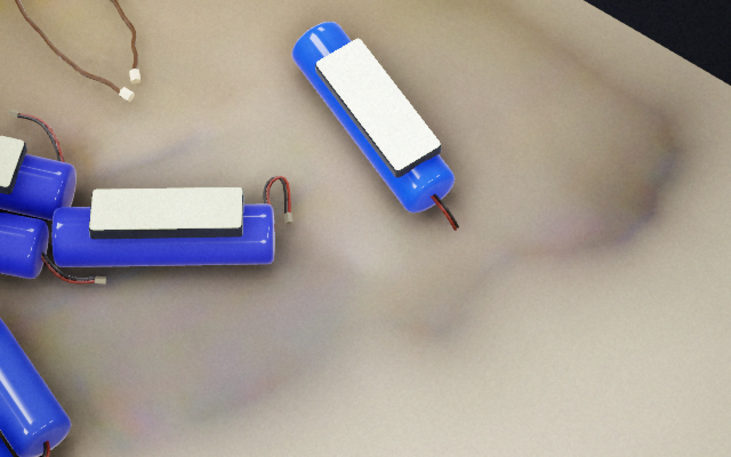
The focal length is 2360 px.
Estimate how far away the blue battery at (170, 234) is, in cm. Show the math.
Actual size ~ 7.2 cm
Endpoints: (52, 251), (292, 217)
Size in pixels = sqrt((292 - 52)**2 + (251 - 217)**2) = 242 px
Depth = focal length * actual size / size in pixels = 2360 * 7.2 / 242 = 70.2 cm
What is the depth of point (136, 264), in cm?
68.6
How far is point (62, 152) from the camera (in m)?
0.704
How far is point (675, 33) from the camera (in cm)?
97.6
